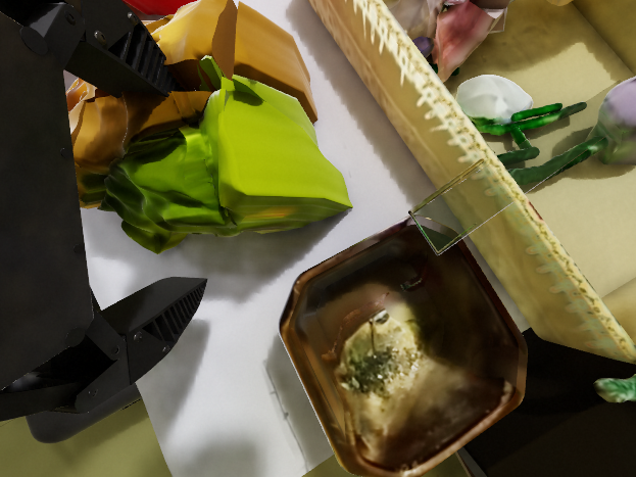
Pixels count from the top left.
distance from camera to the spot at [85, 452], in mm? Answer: ~719 millimetres
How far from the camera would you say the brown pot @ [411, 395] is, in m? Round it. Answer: ~0.18 metres
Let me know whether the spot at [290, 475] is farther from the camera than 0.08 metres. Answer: yes
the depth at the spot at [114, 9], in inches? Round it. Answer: ~4 inches
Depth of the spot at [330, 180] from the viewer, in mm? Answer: ~183 millimetres
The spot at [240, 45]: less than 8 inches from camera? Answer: yes
